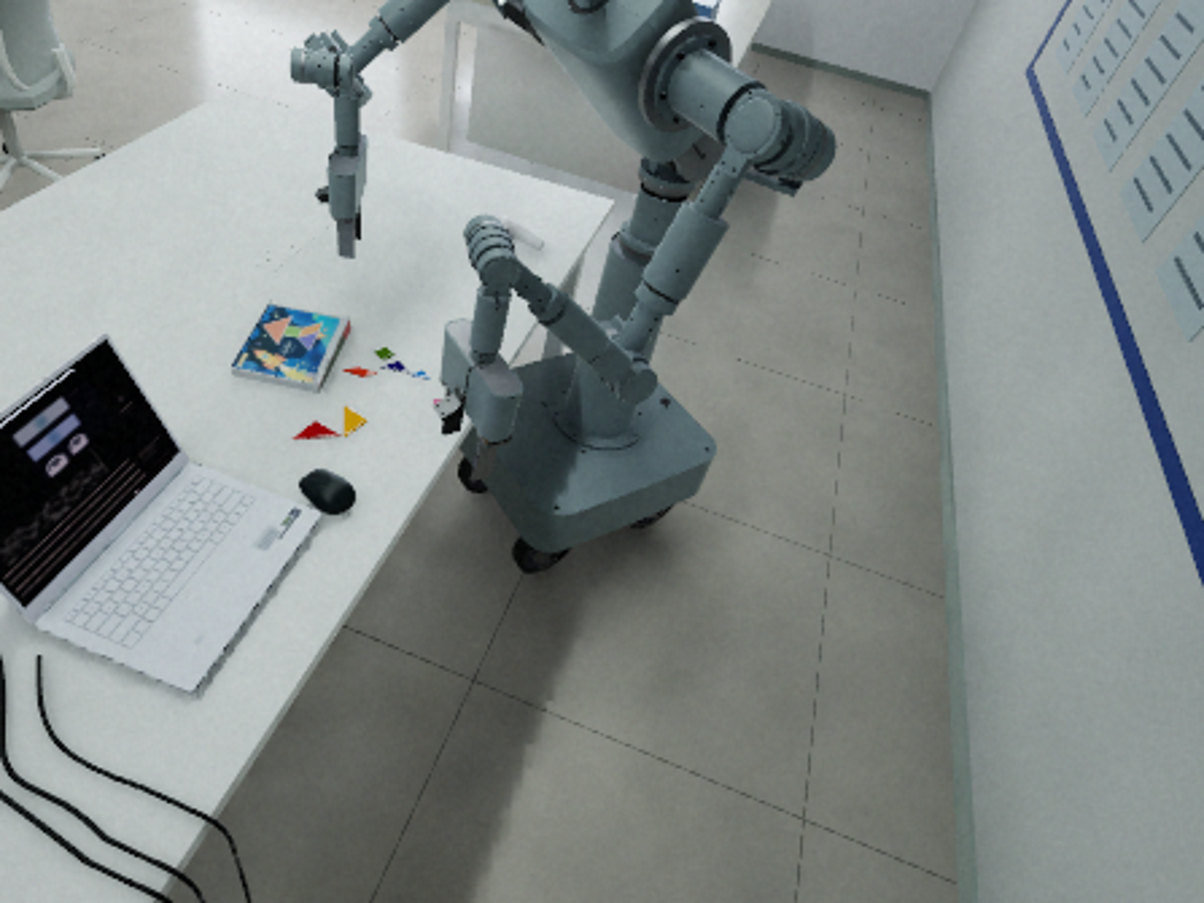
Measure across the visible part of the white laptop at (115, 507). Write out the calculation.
Actual size ≈ 31.8 cm
Edges: (24, 618), (174, 437)
Size in pixels = √((174 − 24)² + (618 − 437)²) = 235 px
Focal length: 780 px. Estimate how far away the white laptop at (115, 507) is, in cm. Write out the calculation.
Depth = focal length × actual size / size in pixels = 780 × 31.8 / 235 = 105.5 cm
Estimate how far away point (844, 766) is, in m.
1.845
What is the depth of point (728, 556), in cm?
224.4
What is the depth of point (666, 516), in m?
2.318
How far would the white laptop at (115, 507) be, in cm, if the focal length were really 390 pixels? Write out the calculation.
Depth = focal length × actual size / size in pixels = 390 × 31.8 / 235 = 52.8 cm
